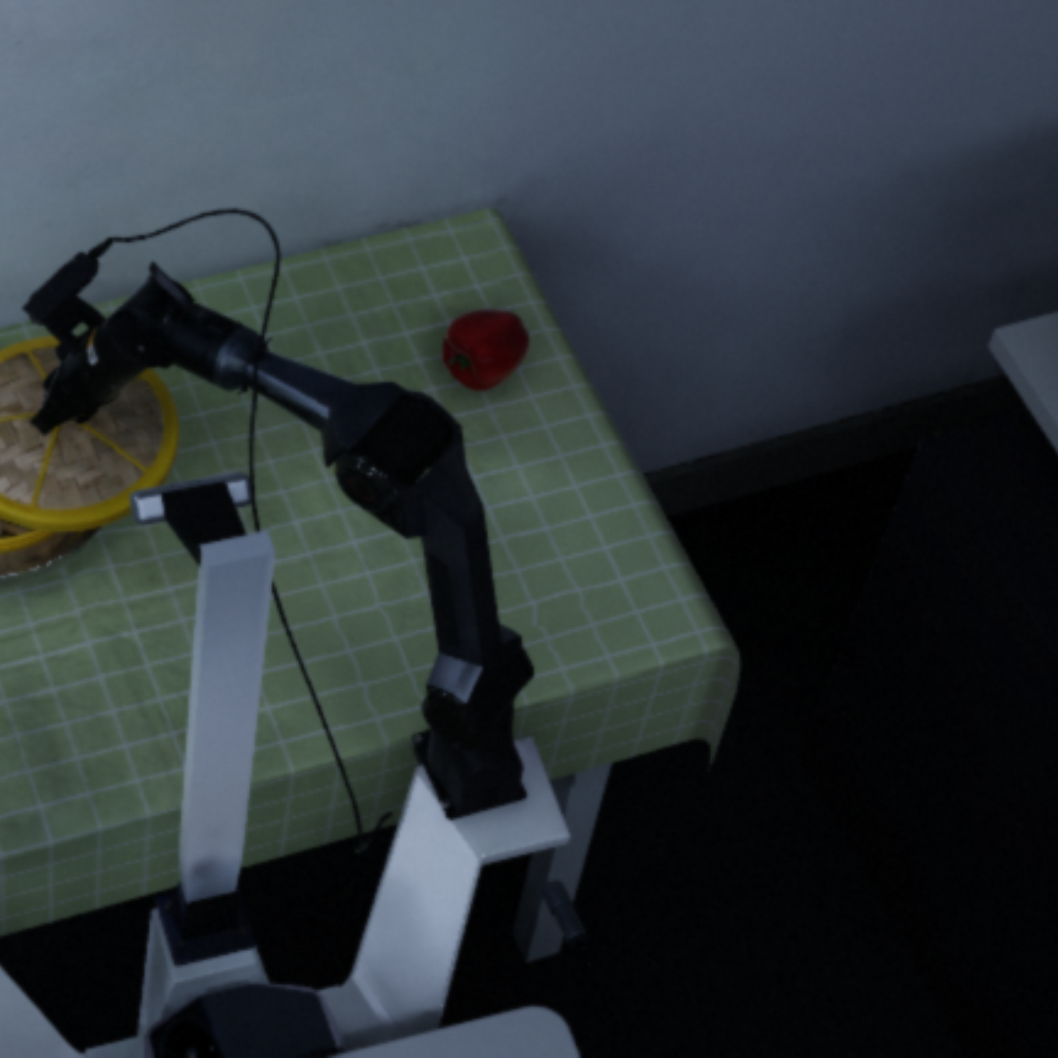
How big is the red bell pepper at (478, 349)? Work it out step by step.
Actual span ≈ 9.1 cm
Opposite edges: (453, 375), (515, 313)
Apparent span = √((515 − 453)² + (375 − 313)²) = 88 px
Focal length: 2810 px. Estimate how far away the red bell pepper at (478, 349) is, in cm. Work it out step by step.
Distance from the camera = focal length × actual span / apparent span = 2810 × 9.1 / 88 = 290.6 cm
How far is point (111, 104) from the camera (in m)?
2.740
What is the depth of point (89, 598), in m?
2.741
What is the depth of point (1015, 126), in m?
3.280
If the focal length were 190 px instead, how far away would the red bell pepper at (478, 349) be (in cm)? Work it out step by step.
Distance from the camera = focal length × actual span / apparent span = 190 × 9.1 / 88 = 19.6 cm
